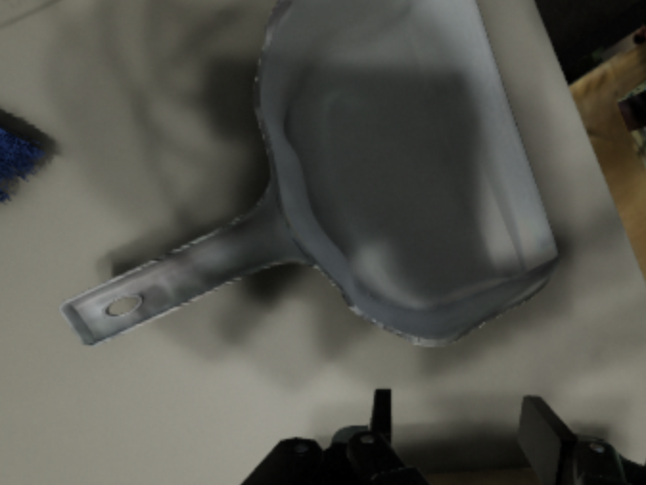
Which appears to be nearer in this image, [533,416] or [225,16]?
[533,416]

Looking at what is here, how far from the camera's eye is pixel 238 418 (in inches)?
12.05

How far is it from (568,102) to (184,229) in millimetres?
322

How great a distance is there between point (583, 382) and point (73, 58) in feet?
1.524

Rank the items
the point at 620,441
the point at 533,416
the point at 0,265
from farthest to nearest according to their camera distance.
1. the point at 620,441
2. the point at 0,265
3. the point at 533,416

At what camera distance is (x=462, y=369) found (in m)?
0.323

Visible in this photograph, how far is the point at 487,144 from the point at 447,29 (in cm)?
8.4

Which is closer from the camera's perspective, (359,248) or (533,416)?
(533,416)

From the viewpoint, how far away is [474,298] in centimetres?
30.9

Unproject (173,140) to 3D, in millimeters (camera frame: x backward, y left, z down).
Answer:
(-313, 93, -60)

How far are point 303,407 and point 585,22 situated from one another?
58.92 inches

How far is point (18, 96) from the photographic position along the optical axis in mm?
307

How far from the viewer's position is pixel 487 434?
0.322m

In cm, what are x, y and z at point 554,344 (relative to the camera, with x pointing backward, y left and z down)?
(-33.2, -21.7, 9.5)

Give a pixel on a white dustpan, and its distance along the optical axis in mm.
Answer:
[369,190], 320 mm

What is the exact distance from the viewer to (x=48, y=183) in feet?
1.002

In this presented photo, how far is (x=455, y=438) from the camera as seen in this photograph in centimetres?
32.0

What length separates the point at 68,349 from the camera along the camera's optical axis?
0.300m
